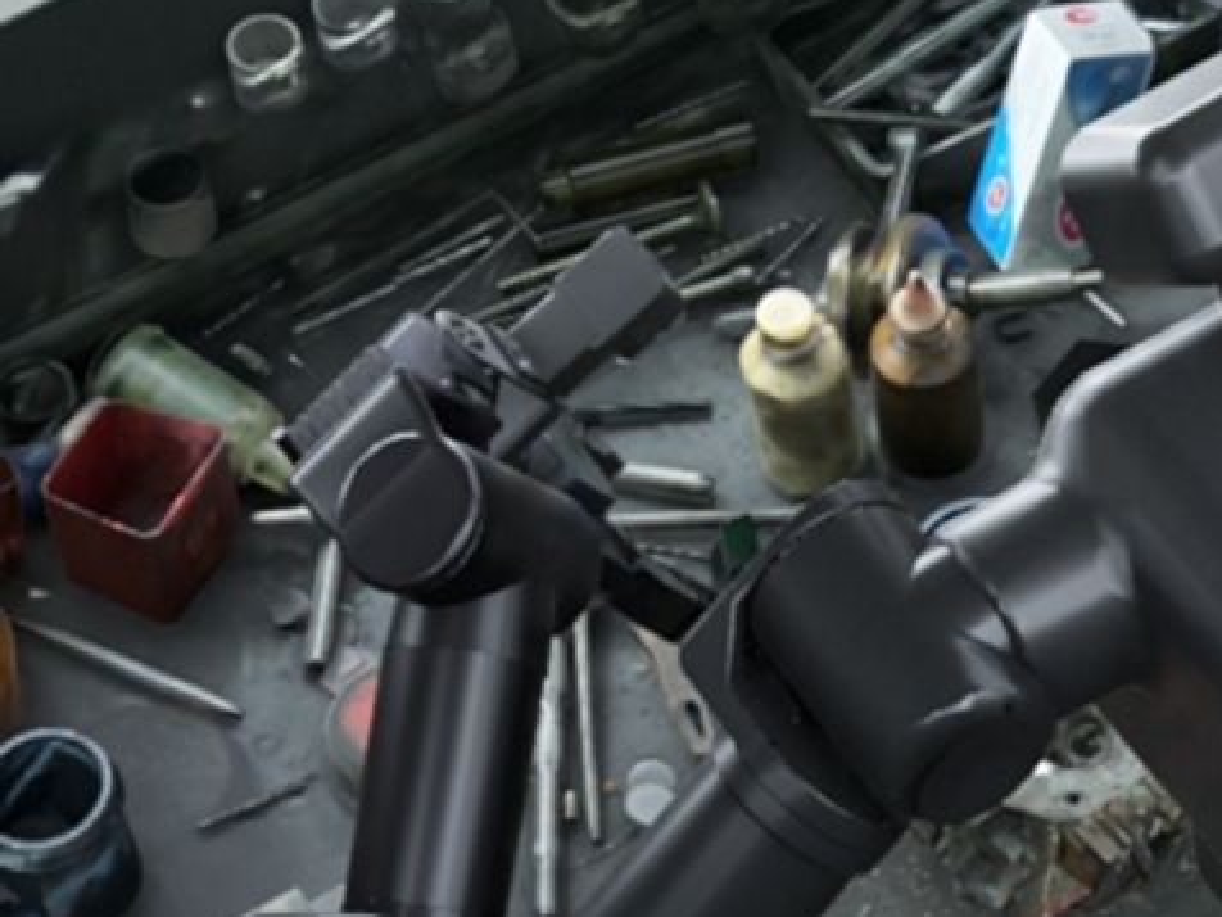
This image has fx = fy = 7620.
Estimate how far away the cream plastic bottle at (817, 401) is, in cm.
403.0
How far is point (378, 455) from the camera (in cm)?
349.0
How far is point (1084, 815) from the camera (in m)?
3.796
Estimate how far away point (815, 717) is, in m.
3.371
